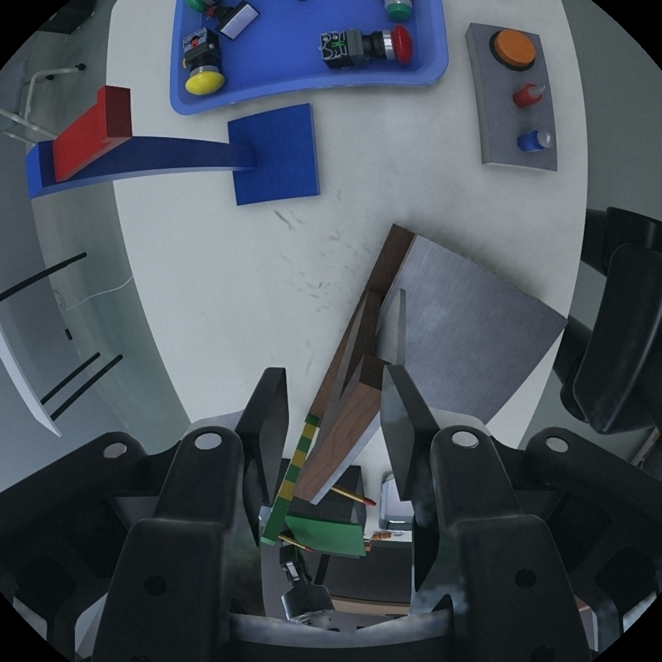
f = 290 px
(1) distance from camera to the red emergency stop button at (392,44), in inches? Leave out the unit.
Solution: 6.1
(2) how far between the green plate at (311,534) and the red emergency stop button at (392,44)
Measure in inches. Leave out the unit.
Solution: 25.8
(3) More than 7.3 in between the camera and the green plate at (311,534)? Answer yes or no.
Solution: Yes
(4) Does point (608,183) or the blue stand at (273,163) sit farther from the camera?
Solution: point (608,183)
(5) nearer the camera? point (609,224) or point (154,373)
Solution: point (609,224)
